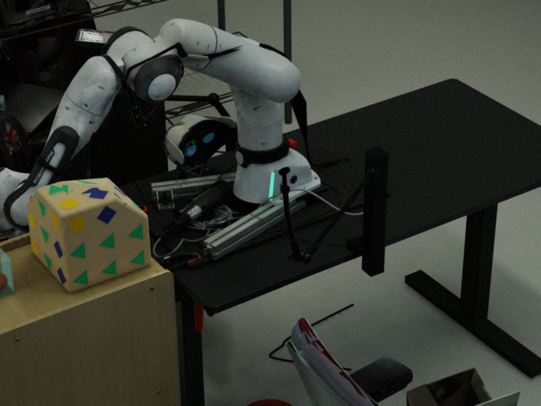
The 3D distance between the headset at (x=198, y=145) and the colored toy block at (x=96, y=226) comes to 1.0 meters.
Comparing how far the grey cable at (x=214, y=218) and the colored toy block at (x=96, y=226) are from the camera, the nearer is the colored toy block.
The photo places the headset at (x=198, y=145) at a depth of 3.5 meters.
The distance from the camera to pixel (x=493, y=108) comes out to 3.9 meters.
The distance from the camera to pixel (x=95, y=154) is 4.6 meters.
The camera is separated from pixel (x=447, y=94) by 3.9 meters.
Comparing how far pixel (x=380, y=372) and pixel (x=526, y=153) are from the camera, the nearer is pixel (x=380, y=372).
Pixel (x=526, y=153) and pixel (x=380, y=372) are 1.1 meters apart.
